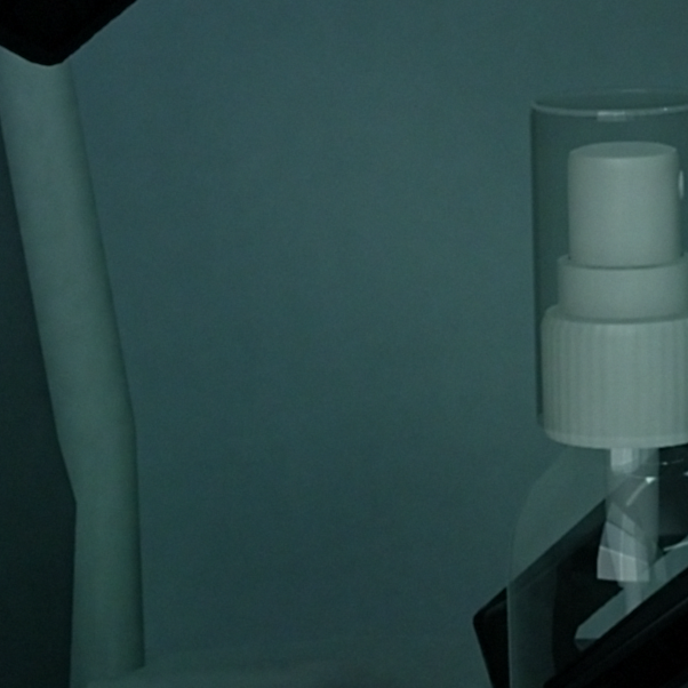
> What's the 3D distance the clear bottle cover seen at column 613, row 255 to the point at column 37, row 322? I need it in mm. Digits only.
704
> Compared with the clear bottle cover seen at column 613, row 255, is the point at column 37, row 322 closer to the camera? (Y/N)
N
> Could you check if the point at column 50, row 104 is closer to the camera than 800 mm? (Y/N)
N
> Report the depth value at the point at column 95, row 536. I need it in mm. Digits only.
1174
